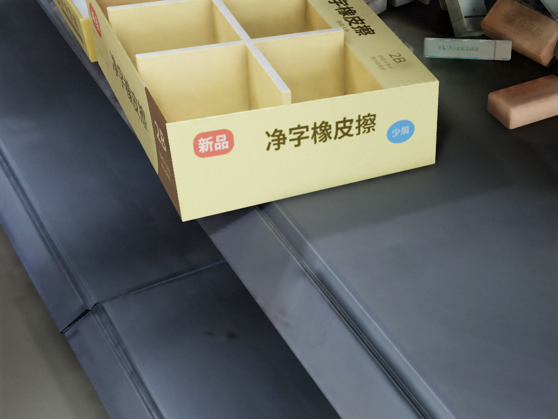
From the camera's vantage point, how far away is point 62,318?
3.709 ft

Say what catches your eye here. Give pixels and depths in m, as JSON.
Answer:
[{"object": "loose brown eraser", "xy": [510, 19], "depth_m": 0.753}, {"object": "yellow display box", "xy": [347, 136], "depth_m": 0.650}]

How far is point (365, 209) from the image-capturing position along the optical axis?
652mm

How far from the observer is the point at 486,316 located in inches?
23.14

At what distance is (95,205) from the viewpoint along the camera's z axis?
1236mm

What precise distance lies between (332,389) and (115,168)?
0.75 metres

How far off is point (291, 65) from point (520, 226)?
158 millimetres

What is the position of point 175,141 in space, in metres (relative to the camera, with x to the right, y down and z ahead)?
(-0.054, -0.035, 0.611)

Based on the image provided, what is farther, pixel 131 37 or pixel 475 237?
pixel 131 37

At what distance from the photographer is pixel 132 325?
1.10m

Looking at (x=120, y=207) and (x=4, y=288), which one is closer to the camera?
(x=120, y=207)

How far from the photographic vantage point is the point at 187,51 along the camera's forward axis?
648mm

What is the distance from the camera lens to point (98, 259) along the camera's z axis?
46.14 inches

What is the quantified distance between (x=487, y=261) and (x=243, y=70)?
0.17 metres

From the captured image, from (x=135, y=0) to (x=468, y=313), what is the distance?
304 mm

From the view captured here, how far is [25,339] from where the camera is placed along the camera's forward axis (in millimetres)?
1264

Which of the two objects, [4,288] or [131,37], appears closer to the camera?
[131,37]

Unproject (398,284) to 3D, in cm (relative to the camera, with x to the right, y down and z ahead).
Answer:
(6.1, 3.8, 60.5)
